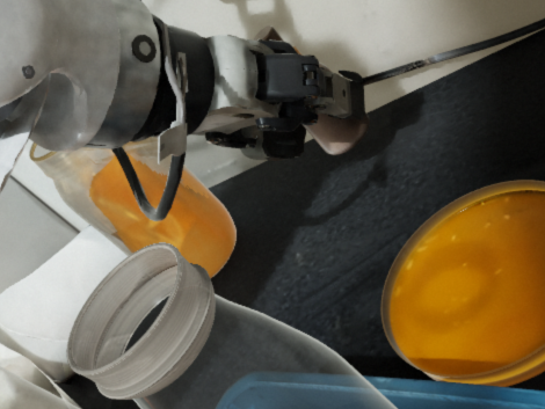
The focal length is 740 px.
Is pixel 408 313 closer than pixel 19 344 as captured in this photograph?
Yes

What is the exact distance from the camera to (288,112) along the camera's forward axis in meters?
0.404

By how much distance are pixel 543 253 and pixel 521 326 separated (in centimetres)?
4.0

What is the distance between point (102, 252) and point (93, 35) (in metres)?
0.294

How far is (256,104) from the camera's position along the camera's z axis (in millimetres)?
379

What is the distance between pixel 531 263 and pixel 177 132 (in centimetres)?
17.4

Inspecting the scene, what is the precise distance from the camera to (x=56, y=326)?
1.806 feet

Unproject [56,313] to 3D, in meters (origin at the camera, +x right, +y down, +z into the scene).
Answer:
(-0.160, 0.081, 0.553)

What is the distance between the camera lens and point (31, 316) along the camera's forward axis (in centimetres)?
54.6

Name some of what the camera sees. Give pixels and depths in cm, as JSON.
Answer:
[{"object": "round dish", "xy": [451, 307], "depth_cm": 36.1}, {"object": "container", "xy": [254, 408], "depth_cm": 19.5}]

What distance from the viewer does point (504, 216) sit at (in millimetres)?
377

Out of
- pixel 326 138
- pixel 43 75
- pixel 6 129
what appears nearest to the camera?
pixel 43 75

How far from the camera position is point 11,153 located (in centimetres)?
30.8

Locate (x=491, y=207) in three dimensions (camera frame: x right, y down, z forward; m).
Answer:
(0.114, 0.002, 0.388)

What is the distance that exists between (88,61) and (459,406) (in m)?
0.196

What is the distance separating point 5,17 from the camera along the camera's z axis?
10.55 inches

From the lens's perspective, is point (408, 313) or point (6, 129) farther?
point (408, 313)

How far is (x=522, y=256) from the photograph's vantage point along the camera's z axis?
35.3 centimetres
